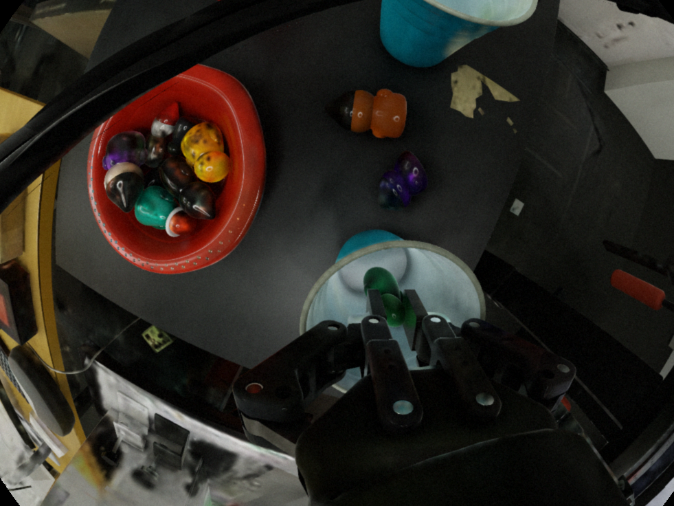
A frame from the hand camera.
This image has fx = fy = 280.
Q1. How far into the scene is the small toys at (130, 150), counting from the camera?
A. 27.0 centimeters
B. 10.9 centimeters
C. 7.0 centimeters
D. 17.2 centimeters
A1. D. 17.2 centimeters

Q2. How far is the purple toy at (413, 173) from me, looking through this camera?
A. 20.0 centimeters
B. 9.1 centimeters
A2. A. 20.0 centimeters

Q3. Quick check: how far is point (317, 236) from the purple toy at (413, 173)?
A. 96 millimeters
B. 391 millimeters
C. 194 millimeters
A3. A. 96 millimeters

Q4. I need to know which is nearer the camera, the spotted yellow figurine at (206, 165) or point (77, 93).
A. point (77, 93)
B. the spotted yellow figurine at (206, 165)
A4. A. point (77, 93)

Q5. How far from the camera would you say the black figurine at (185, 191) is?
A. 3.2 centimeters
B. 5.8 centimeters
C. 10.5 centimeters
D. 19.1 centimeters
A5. D. 19.1 centimeters

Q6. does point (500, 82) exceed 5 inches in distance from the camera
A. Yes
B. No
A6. A. Yes

